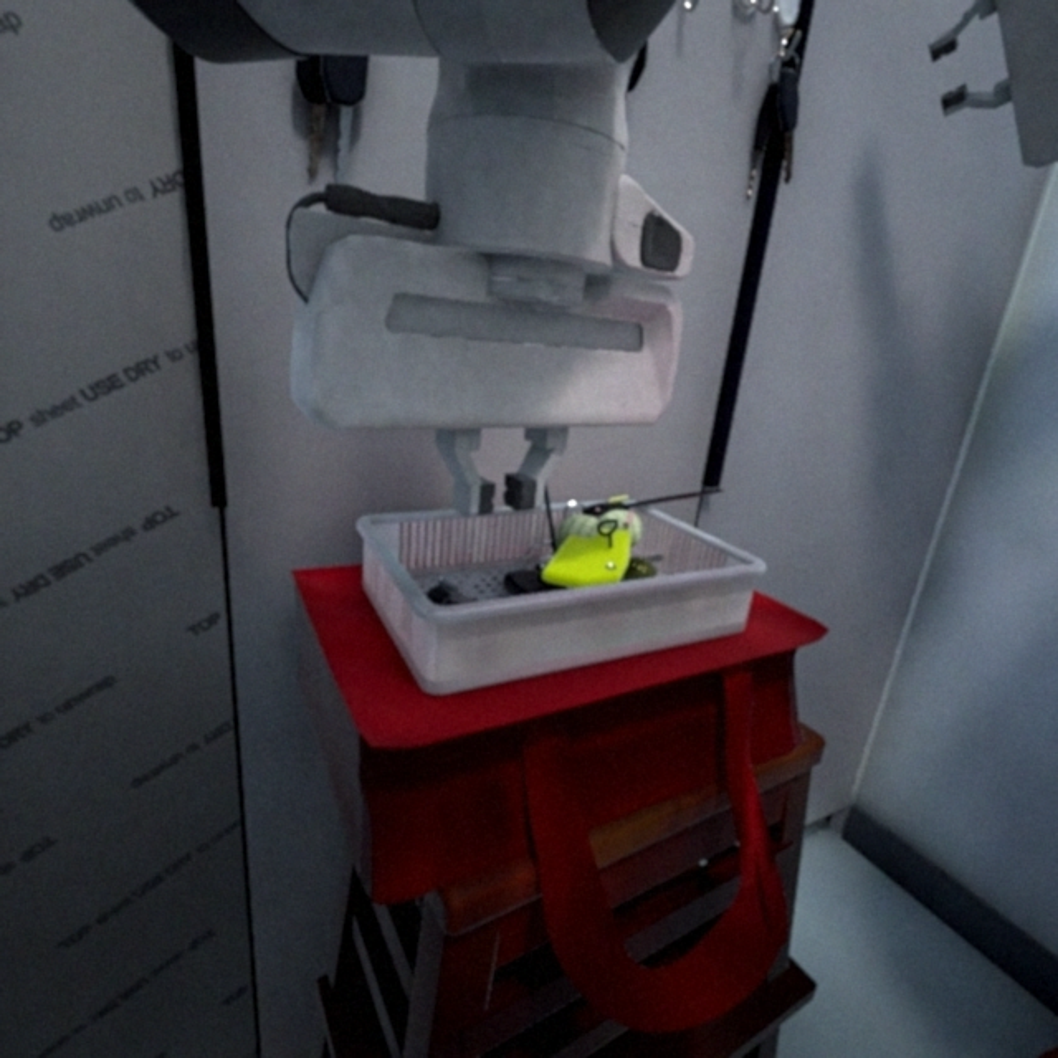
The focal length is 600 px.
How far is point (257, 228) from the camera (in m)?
0.365
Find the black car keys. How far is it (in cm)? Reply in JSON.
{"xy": [319, 80], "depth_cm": 34.6}
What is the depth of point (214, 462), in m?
0.383
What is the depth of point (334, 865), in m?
0.544
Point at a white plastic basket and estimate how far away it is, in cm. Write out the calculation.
Position in the image: (691, 597)
Endpoints: (373, 606), (753, 583)
Size in the image = √((753 − 373)² + (606 − 583)²) = 381 px
True size ≈ 23.9 cm
Depth = focal length × true size / size in the image = 600 × 23.9 / 381 = 37.6 cm
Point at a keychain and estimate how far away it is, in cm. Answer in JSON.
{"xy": [574, 559], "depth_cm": 38.8}
